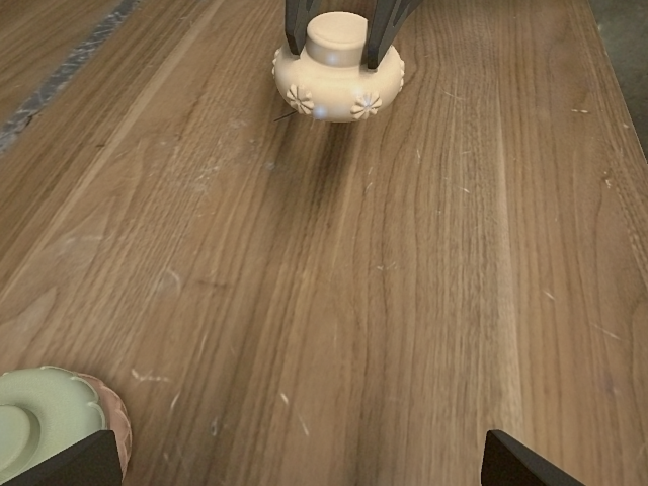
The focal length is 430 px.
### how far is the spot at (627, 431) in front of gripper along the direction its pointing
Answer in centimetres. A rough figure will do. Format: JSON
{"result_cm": 10}

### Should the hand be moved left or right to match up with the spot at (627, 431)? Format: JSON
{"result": "right"}

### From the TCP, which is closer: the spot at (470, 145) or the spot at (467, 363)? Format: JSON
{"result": "spot at (467, 363)"}

